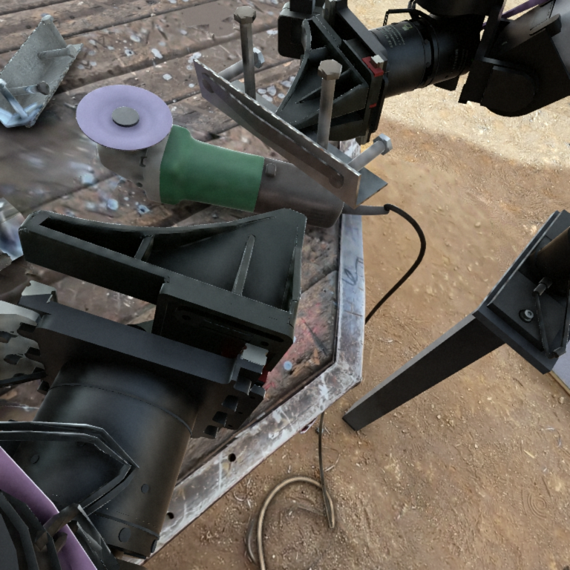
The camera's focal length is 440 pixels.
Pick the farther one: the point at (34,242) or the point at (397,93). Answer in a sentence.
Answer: The point at (397,93) is farther.
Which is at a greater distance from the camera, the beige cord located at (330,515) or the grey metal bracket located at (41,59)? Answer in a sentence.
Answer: That's the beige cord.
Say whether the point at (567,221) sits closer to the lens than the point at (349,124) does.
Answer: No
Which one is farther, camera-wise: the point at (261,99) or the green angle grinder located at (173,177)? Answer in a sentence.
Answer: I'd go with the green angle grinder located at (173,177).
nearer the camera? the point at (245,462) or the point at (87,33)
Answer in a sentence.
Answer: The point at (245,462) is closest.
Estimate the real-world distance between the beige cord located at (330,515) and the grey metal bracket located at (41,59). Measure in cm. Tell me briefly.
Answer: Around 106.9 centimeters.
